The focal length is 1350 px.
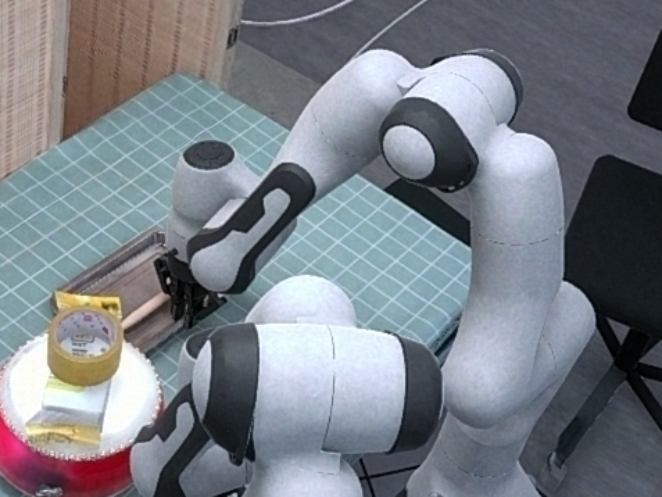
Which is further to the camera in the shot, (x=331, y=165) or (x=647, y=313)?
(x=647, y=313)

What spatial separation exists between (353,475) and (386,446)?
0.128ft

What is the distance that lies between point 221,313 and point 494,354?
2.065 feet

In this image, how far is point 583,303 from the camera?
171.9 centimetres

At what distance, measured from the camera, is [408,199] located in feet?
10.471

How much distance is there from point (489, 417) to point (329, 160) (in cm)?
36.4

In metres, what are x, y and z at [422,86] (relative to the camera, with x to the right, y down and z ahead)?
(0.104, -0.184, 1.529)

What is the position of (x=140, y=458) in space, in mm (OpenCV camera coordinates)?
(-207, 229, 1485)

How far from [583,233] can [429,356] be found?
66.58 inches

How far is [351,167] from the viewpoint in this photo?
1.656 m

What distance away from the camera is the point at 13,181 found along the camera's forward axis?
2231 millimetres

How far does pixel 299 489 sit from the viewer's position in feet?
3.749

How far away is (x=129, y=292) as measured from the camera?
210.7 cm

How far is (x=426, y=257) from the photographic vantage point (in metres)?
2.286

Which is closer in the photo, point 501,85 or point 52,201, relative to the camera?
point 501,85

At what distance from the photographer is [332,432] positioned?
1139mm

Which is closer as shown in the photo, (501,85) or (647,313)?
(501,85)
